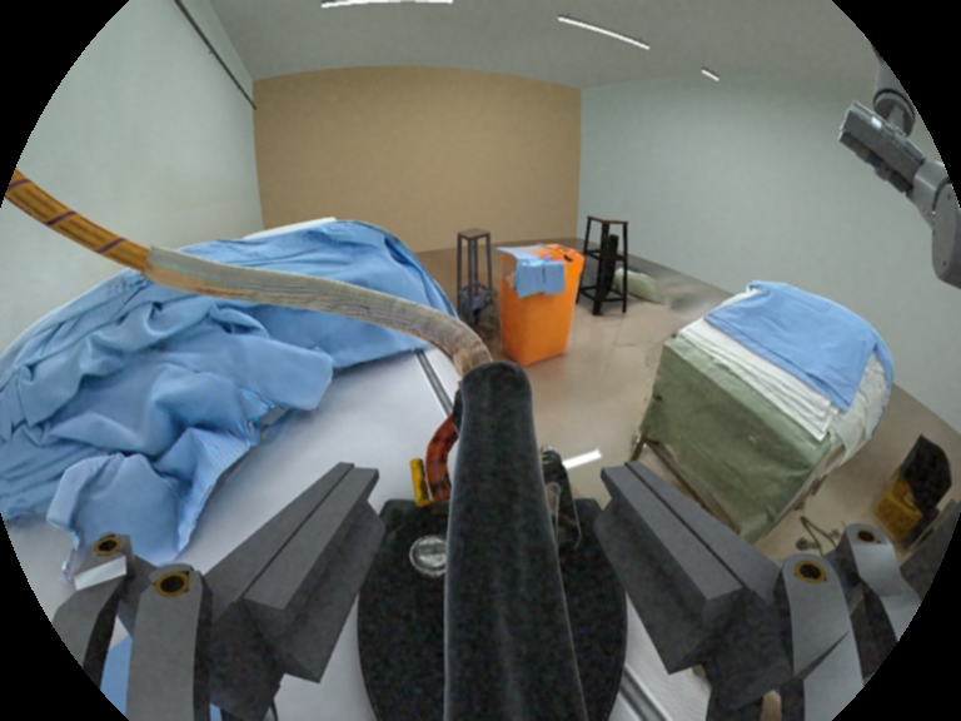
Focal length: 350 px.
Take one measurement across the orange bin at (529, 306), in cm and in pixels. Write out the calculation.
Actual size ≈ 42.7 cm
Edge pixels: (501, 307), (575, 302)
Size in pixels = √((575 − 501)² + (307 − 302)²) = 74 px
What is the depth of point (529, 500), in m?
0.09
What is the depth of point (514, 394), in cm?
12.9
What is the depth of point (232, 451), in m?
0.20
